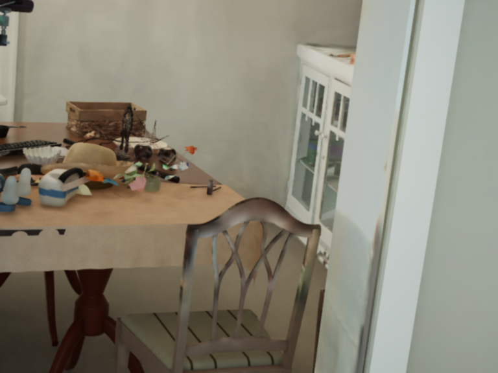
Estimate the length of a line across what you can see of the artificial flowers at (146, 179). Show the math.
Physical span ≈ 10.4 cm
Endpoints: (140, 191), (154, 164)
Span in pixels = √((154 - 140)² + (191 - 164)²) = 30 px
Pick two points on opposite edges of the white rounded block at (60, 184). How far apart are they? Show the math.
Physical span ≈ 10.8 cm
Endpoints: (48, 172), (71, 196)
Span in pixels = √((71 - 48)² + (196 - 172)²) = 33 px
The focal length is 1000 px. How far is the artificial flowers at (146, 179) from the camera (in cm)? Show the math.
Depth = focal length · physical span / span in pixels = 1000 · 10.4 / 30 = 346.7 cm
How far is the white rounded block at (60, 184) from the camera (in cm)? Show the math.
Depth = focal length · physical span / span in pixels = 1000 · 10.8 / 33 = 327.3 cm
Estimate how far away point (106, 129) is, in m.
4.297
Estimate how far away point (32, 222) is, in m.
2.994
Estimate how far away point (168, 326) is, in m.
3.172
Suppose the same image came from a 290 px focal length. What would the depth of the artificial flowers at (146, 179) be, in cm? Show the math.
Depth = focal length · physical span / span in pixels = 290 · 10.4 / 30 = 100.5 cm
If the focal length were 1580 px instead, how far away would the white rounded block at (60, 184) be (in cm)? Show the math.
Depth = focal length · physical span / span in pixels = 1580 · 10.8 / 33 = 517.1 cm
